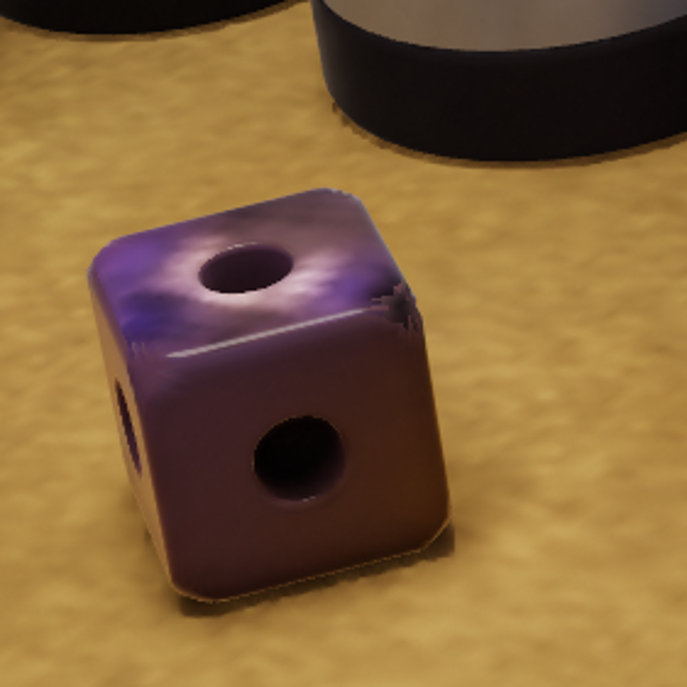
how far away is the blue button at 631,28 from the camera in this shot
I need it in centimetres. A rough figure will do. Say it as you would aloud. Sixty-three centimetres.
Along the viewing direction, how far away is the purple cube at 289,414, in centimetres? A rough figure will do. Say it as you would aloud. Fifty-four centimetres.
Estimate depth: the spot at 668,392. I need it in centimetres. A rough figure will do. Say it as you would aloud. Fifty-eight centimetres.
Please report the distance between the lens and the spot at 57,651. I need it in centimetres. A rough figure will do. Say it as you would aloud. Fifty-five centimetres.
